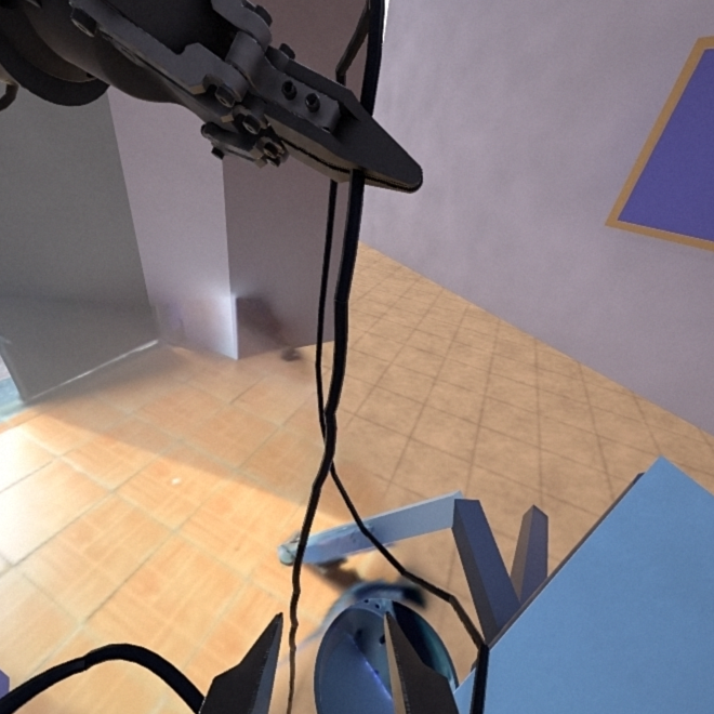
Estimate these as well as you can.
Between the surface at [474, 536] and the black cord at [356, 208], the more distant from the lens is the surface at [474, 536].
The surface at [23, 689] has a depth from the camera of 13 centimetres.
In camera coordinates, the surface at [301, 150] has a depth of 14 centimetres.
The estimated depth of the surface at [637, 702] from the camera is 18 centimetres.
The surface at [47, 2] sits 13 centimetres from the camera.
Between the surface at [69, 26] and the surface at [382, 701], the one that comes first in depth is the surface at [69, 26].
